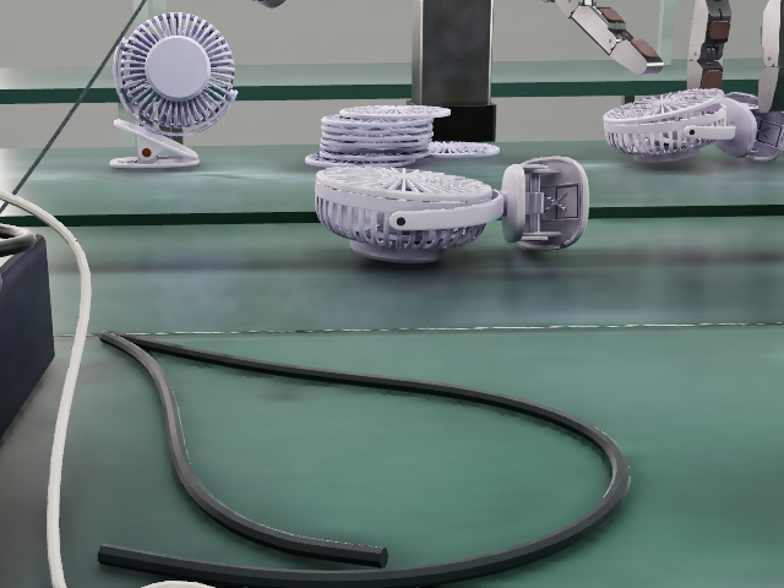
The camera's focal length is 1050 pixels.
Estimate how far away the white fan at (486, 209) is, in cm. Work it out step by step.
Real size ≈ 20.1 cm
Edges: (325, 227), (588, 199)
Apparent size = √((588 − 325)² + (227 − 199)²) = 264 px
Distance from the camera = focal length × real size ÷ apparent size = 1050 × 20.1 ÷ 264 = 79.9 cm
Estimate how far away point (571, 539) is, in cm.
37.7
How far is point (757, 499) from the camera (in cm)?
41.7
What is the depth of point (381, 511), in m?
0.410
